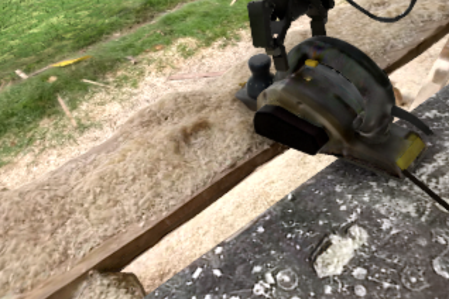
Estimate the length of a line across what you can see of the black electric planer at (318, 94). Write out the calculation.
Actual span ~ 27.4 cm
Endpoints: (248, 67), (419, 134)
Span in pixels = sqrt((419 - 248)**2 + (134 - 67)**2) = 184 px
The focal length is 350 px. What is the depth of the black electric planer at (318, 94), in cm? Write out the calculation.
Distance = focal length * actual span / span in pixels = 350 * 27.4 / 184 = 52.1 cm
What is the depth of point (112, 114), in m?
2.187
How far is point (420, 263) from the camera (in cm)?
37.6
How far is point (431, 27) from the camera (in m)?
0.770
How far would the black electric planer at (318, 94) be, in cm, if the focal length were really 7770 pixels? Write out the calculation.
Distance = focal length * actual span / span in pixels = 7770 * 27.4 / 184 = 1157.1 cm
